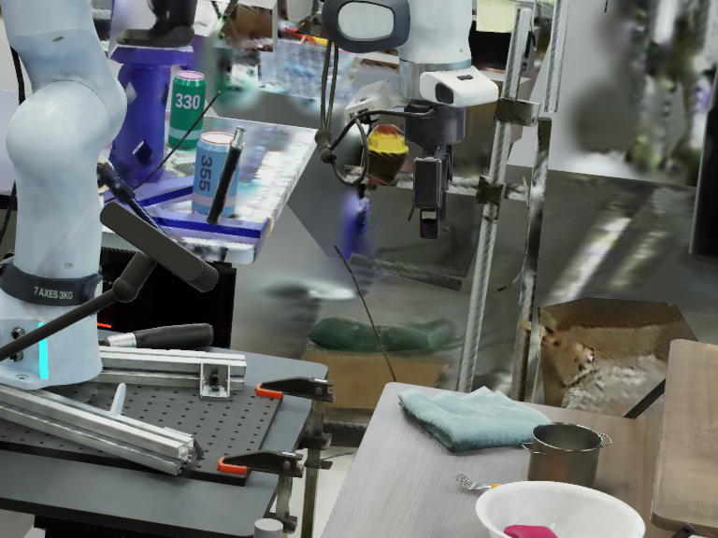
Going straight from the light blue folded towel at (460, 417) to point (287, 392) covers 0.24 meters.
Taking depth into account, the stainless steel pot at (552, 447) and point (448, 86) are 0.56 meters apart.
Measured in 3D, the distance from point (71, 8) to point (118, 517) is 0.63 meters.
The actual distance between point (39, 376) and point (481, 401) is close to 0.67 meters.
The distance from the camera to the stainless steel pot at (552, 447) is 3.20 meters.
